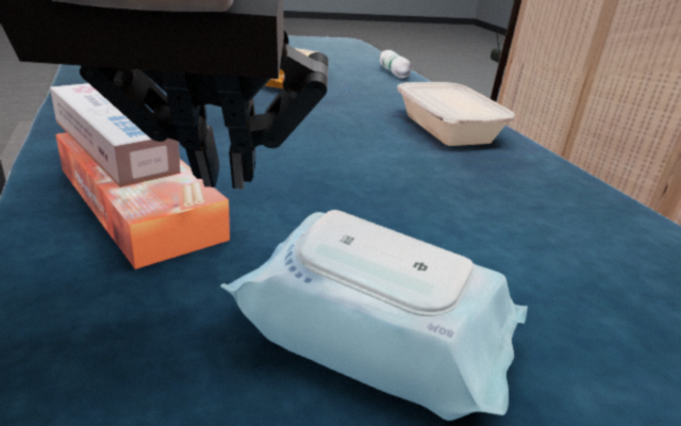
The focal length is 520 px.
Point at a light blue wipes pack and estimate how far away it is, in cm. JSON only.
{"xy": [348, 287], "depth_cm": 32.5}
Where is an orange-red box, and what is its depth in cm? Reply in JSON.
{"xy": [150, 206], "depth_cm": 43.9}
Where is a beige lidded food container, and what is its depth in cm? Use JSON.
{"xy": [446, 134], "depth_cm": 74.0}
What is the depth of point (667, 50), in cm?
102.7
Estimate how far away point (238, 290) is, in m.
0.356
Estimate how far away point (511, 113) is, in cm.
75.7
